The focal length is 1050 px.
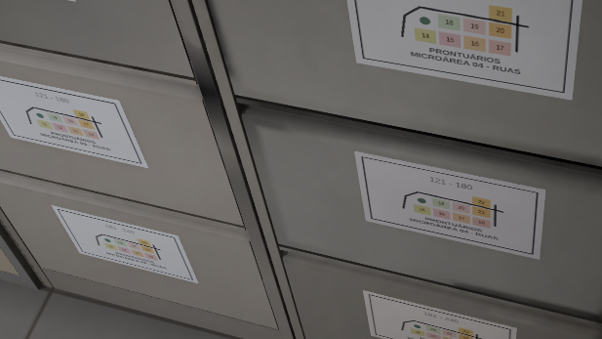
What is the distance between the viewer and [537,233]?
117.9 cm

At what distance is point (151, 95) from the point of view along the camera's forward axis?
1210 mm

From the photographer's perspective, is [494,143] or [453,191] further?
[453,191]

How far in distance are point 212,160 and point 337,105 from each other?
237 millimetres

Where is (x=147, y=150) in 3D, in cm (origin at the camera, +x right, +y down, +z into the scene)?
(-19.2, -2.3, 132.1)

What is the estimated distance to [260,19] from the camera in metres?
1.034

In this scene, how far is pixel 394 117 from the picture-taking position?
3.580ft

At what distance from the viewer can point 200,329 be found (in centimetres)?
174.9

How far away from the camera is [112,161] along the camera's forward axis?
1376 millimetres

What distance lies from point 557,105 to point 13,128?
0.744 metres

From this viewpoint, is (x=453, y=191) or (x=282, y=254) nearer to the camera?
(x=453, y=191)

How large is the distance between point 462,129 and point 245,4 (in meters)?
0.253

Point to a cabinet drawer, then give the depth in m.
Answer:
(352, 325), 1.548 m

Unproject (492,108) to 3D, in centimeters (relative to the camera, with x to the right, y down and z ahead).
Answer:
(18.6, -5.9, 102.5)

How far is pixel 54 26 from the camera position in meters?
1.163

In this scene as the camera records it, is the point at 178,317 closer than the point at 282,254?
No

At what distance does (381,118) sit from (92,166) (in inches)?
18.81

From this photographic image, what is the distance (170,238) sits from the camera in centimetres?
150.9
